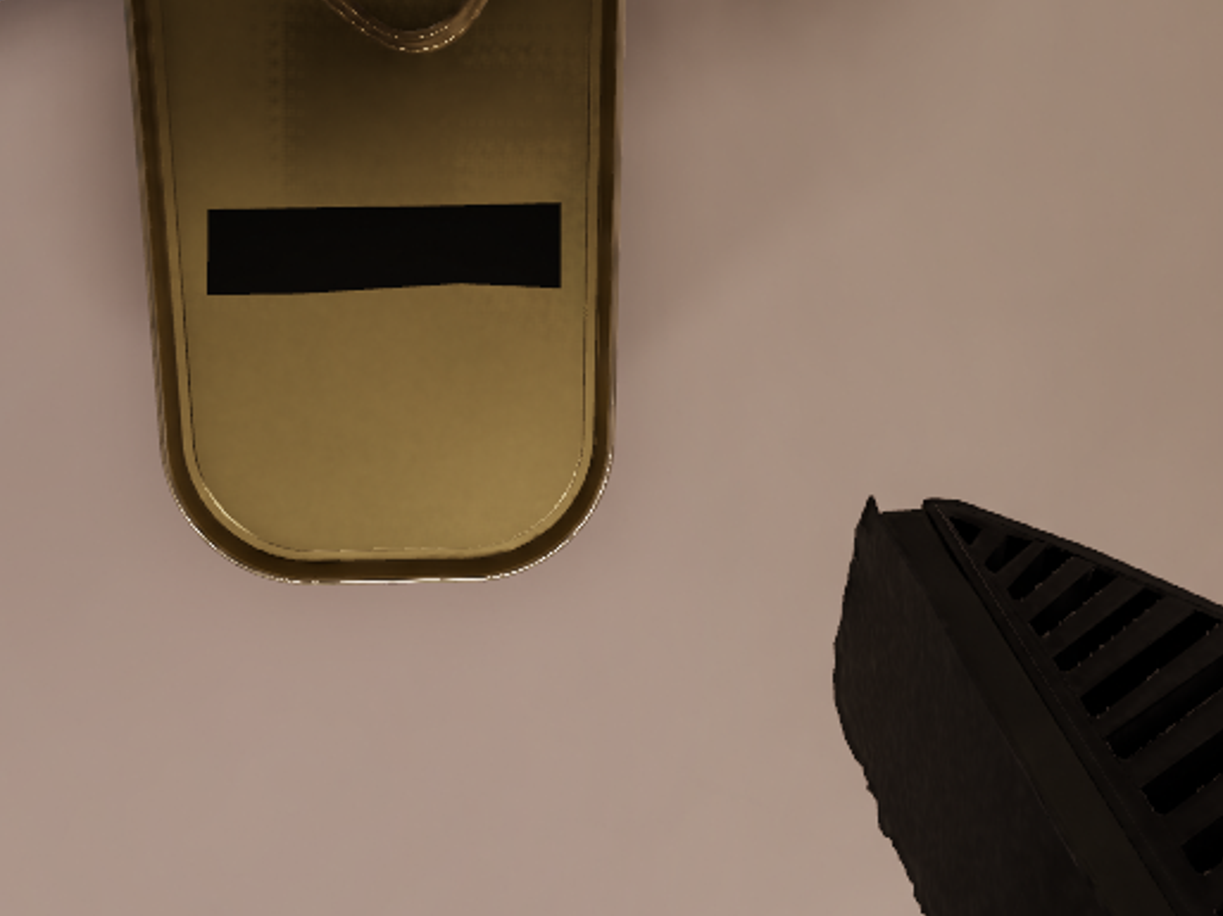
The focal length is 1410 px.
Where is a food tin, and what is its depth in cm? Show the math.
Position in the image: (429, 265)
Opposite edges: (133, 135), (623, 135)
Size in the image = 623 - 133 = 490 px
True size ≈ 5.6 cm
Distance = focal length * true size / size in the image = 1410 * 5.6 / 490 = 16.1 cm
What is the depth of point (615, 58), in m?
0.16
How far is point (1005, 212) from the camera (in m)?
0.22
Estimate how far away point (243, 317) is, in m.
0.17
